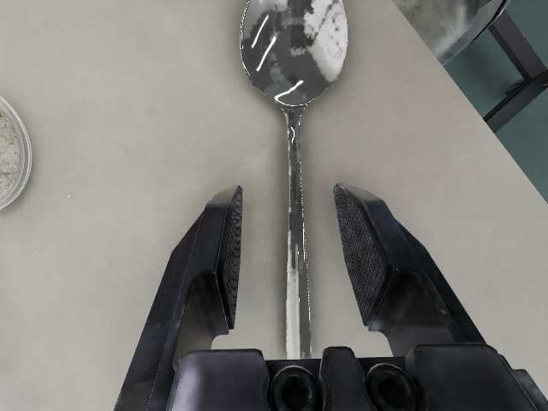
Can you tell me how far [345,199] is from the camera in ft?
0.289

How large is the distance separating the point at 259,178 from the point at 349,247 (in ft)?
0.181

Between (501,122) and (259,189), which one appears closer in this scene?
(259,189)

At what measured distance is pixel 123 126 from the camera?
11.7 cm

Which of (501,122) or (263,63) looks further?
(501,122)

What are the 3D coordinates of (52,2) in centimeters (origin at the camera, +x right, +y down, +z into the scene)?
(-9.4, -8.7, 10.9)

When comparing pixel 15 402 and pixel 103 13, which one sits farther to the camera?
pixel 15 402

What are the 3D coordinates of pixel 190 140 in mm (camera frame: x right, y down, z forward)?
(-38, -30, 118)

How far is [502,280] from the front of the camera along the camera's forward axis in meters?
0.131

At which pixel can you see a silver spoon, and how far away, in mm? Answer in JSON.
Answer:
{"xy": [301, 32], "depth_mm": 107}

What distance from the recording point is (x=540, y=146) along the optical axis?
898 mm

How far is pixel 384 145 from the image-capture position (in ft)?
0.397

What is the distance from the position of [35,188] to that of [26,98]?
0.131 feet

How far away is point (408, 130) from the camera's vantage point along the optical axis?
0.120m

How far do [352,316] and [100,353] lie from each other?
130 mm

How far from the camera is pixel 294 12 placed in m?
0.103

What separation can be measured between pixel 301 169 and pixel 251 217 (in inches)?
1.31

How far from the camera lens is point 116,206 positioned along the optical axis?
0.399ft
